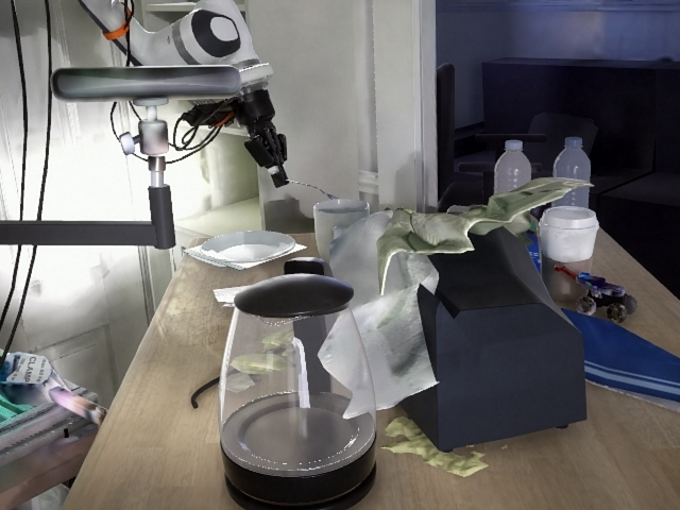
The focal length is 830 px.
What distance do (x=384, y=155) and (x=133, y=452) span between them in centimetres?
110.7

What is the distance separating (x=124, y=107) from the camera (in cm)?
205.8

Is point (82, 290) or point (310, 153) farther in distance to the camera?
point (82, 290)

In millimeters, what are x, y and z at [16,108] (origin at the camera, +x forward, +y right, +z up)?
(1870, -725, 328)

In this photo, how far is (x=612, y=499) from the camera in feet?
2.608

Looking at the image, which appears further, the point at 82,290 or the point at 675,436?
the point at 82,290

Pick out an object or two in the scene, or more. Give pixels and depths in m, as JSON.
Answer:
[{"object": "pale green cloth", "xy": [422, 226], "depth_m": 0.822}, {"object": "glass kettle", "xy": [271, 445], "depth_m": 0.751}, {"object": "light green cloth", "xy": [404, 427], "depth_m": 0.927}, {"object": "white dish", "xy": [261, 247], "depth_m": 1.539}, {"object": "blue packaging", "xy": [612, 347], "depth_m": 0.986}]

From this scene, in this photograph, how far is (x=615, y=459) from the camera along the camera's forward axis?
859 mm

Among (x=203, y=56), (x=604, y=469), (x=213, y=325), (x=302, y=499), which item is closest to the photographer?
(x=302, y=499)

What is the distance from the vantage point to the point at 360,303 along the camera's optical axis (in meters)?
0.855

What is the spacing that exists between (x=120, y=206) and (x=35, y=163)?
252 millimetres

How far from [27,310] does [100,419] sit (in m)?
1.063

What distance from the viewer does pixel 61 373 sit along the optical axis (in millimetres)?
2079

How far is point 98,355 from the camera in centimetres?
215.1

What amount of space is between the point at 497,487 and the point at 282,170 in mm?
853

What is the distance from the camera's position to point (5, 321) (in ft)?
6.377

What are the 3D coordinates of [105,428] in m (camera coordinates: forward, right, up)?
(0.956, -0.268, -0.199)

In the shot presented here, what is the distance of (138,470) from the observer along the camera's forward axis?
869mm
